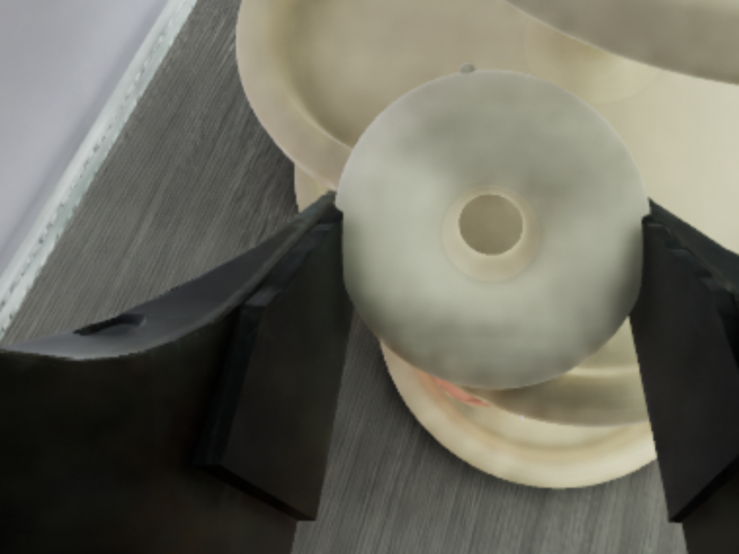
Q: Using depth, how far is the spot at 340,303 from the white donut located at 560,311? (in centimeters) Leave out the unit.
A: 4.5
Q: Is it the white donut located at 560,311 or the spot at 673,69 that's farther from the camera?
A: white donut located at 560,311
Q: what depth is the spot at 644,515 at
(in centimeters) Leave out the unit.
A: 28.4
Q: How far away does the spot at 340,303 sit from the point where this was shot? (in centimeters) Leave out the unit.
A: 13.5
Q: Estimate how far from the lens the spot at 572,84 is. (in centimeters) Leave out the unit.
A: 19.2
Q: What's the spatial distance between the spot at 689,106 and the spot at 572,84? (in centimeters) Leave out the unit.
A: 3.8
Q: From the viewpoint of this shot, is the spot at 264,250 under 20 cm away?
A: Yes
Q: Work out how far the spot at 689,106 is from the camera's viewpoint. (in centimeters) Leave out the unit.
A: 18.2
